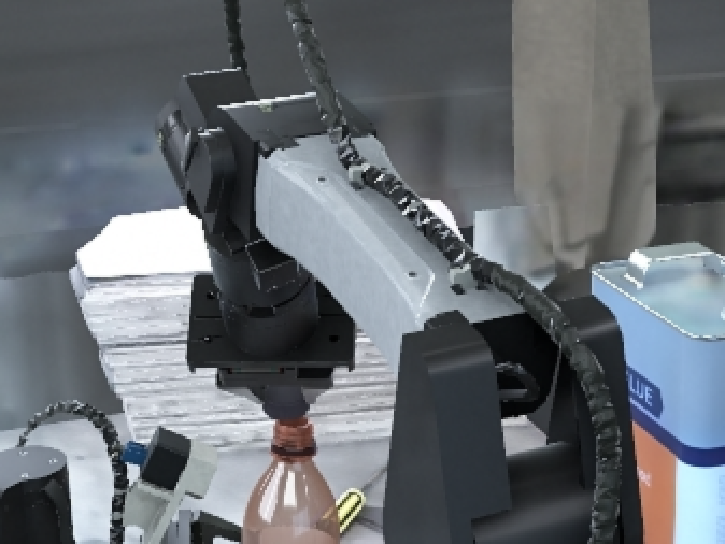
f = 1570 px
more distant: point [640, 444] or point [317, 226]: Point [640, 444].
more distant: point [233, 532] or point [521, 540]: Point [233, 532].
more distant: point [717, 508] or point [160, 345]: Point [160, 345].
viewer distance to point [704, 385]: 112.8 cm.
